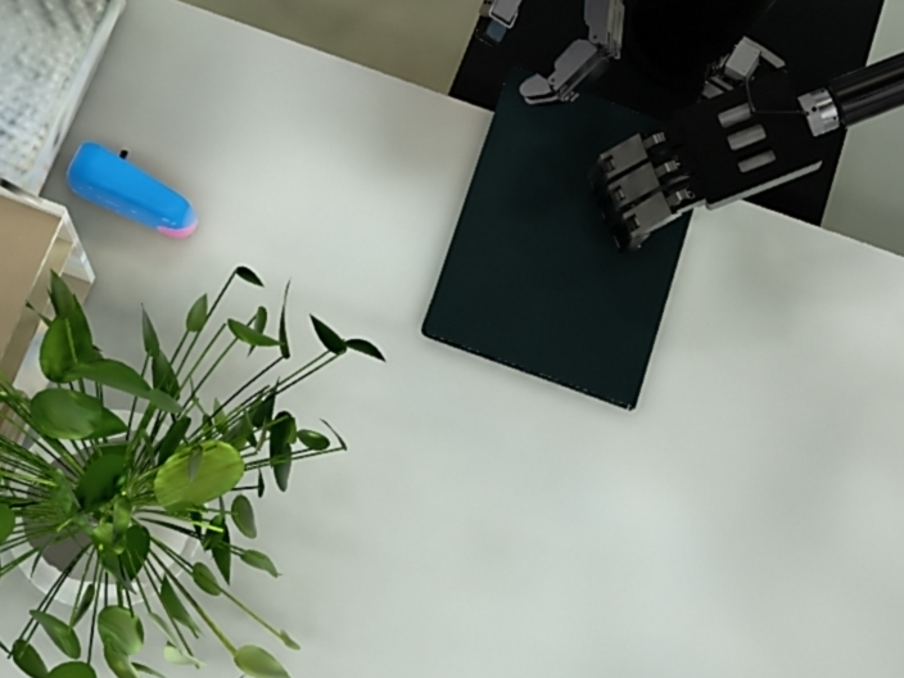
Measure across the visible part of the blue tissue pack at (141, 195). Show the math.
Real size ≈ 13.6 cm
Edges: (72, 161), (197, 224)
Apparent size = √((197 - 72)² + (224 - 161)²) = 140 px
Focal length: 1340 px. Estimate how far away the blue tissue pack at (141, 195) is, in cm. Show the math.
Distance from the camera = focal length · real size / apparent size = 1340 · 13.6 / 140 = 130.2 cm
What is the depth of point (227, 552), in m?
1.132
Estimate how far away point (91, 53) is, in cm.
138.5
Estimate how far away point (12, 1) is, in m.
1.360
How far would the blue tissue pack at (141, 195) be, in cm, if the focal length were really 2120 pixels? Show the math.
Distance from the camera = focal length · real size / apparent size = 2120 · 13.6 / 140 = 205.9 cm
